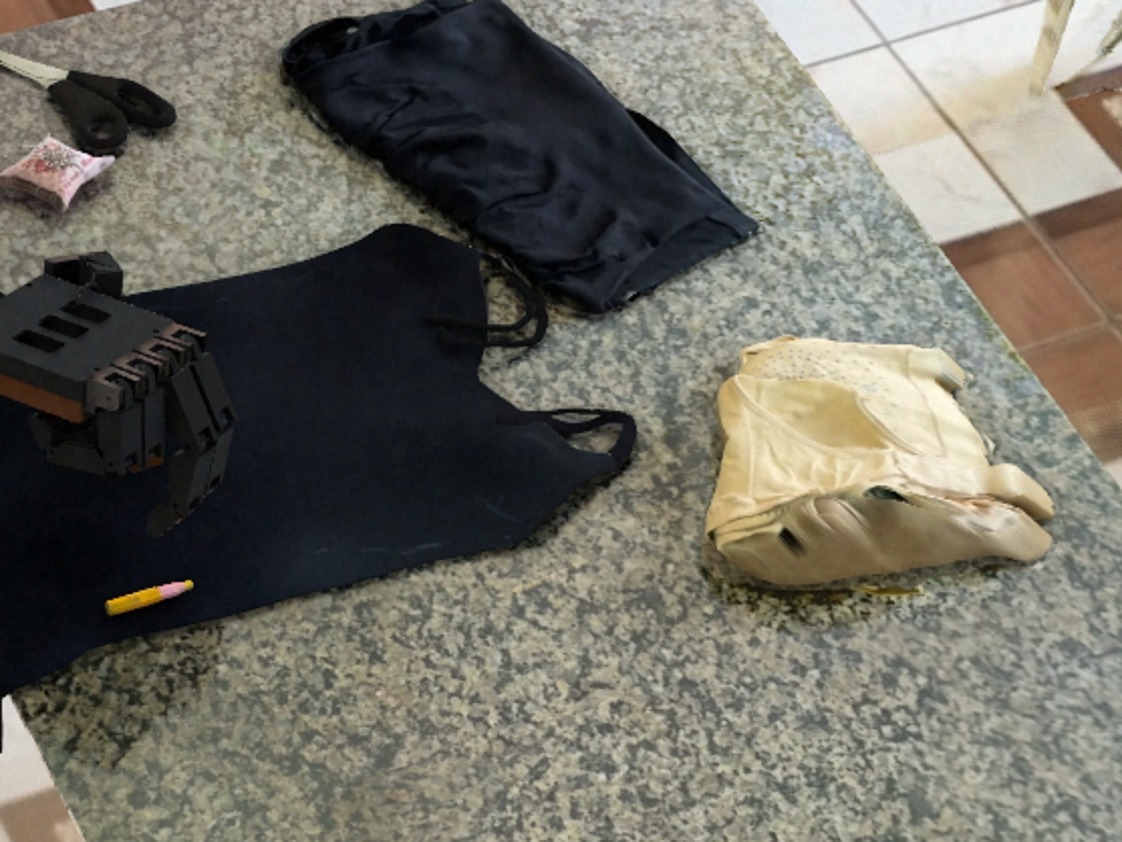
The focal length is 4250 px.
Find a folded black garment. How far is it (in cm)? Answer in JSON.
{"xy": [605, 172], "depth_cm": 349.0}
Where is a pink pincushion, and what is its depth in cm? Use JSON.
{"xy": [45, 176], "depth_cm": 341.7}
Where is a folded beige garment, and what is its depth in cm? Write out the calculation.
Location: (808, 466)
Edge pixels: (723, 454), (1033, 480)
Span in pixels = √((1033 − 723)² + (480 − 454)²) = 311 px
Real span ≈ 24.4 cm
Depth = focal length × real span / span in pixels = 4250 × 24.4 / 311 = 333.4 cm
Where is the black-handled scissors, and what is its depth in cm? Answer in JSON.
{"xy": [87, 97], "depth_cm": 350.0}
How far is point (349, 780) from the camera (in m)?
3.055
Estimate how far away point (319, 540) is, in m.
3.204
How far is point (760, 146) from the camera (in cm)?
357.0
